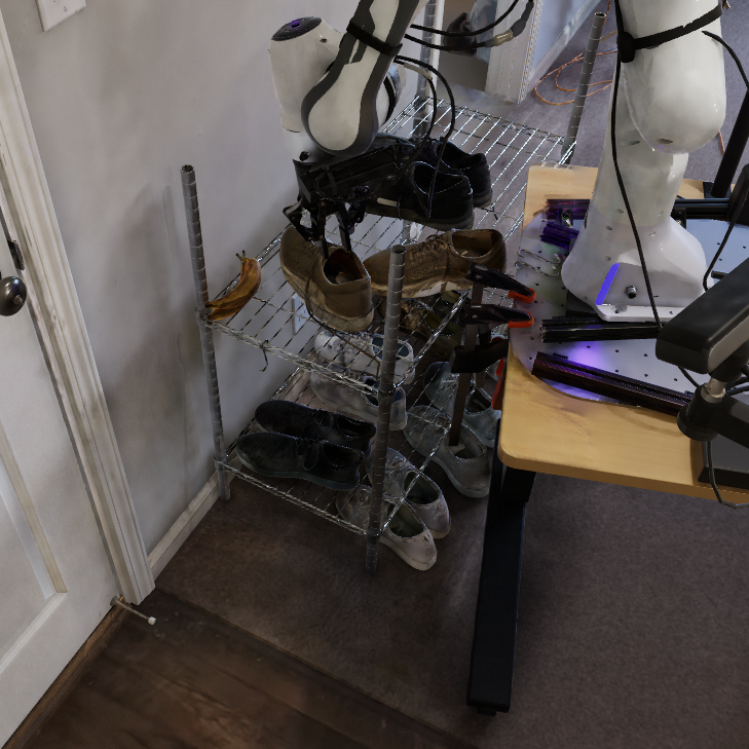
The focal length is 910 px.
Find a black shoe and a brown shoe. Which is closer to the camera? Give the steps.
Black shoe: at (283, 461), depth ≈ 191.9 cm
Brown shoe: at (332, 287), depth ≈ 160.2 cm
Depths: 160.2 < 191.9
Closer: brown shoe
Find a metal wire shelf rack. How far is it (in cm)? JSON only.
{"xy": [376, 501], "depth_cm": 177.5}
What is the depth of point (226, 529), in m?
2.039
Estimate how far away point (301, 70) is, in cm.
119.0
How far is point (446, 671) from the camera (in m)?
1.825
